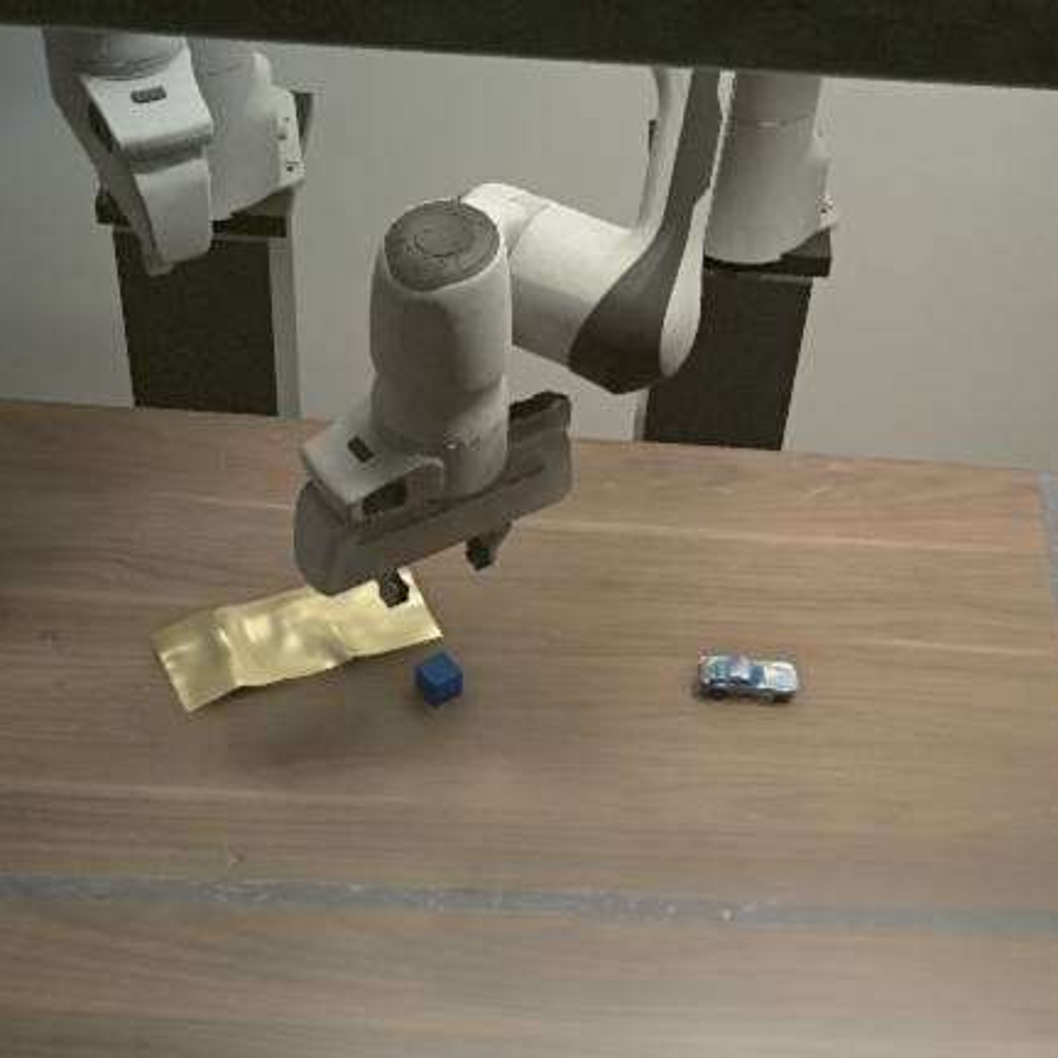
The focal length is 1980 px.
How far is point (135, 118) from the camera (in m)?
1.218
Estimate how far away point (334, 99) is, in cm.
243.4
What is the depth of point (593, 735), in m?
1.428
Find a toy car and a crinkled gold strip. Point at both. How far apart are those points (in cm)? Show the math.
Toy car: pixel (711, 669), depth: about 146.0 cm
Crinkled gold strip: pixel (273, 637), depth: about 146.2 cm
Difference across the image: about 32.5 cm
Depth difference = 146.2 - 146.0 = 0.2 cm
Distance = sqrt(difference across the image^2 + depth difference^2) = sqrt(32.5^2 + 0.2^2) = 32.5 cm
